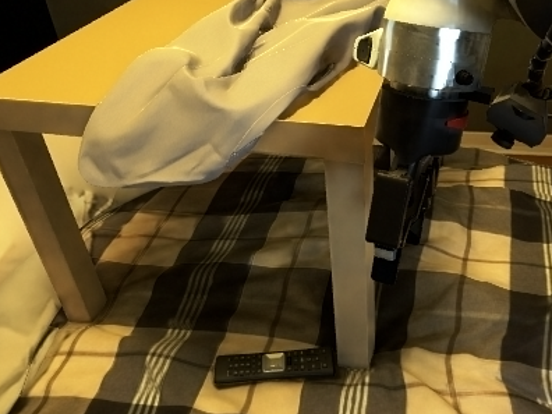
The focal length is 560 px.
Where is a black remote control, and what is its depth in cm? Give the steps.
Position in the image: (236, 363)
Edge pixels: (214, 368), (334, 361)
Span in the image = sqrt((334 - 214)^2 + (368 - 361)^2) = 120 px
Physical span: about 18.3 cm
Depth = focal length * physical span / span in the image = 560 * 18.3 / 120 = 85.4 cm
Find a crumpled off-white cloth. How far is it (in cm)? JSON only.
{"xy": [173, 106], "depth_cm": 66.5}
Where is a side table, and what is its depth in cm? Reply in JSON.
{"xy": [70, 95], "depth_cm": 73.5}
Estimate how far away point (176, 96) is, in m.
0.664
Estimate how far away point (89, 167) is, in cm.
68.9
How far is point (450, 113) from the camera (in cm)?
44.6
